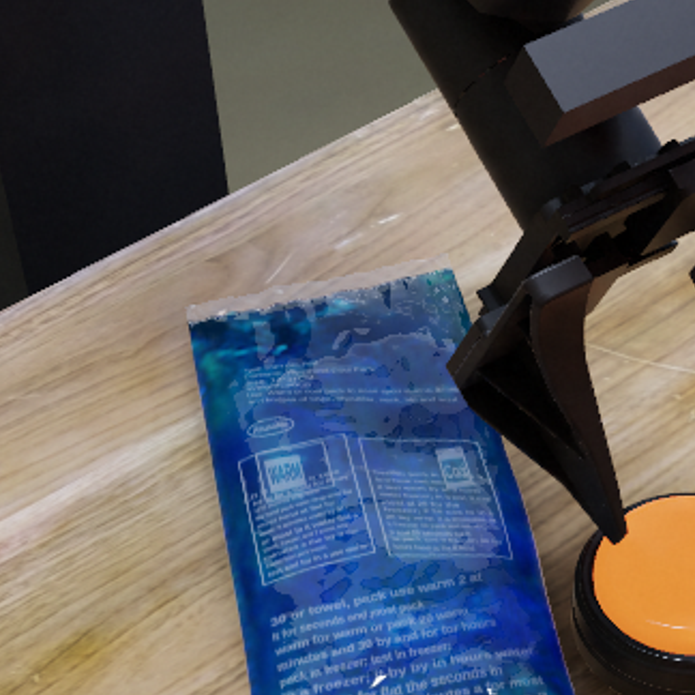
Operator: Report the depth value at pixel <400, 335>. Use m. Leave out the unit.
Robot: 1.028
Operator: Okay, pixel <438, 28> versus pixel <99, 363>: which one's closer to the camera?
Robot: pixel <438, 28>
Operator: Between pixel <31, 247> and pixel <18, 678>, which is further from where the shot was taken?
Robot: pixel <31, 247>
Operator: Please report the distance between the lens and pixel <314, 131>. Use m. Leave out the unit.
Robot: 2.516
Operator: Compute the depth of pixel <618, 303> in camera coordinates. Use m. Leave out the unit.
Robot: 1.048
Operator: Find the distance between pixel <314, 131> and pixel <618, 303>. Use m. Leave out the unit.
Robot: 1.489
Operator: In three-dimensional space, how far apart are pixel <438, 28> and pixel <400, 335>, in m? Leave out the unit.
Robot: 0.205
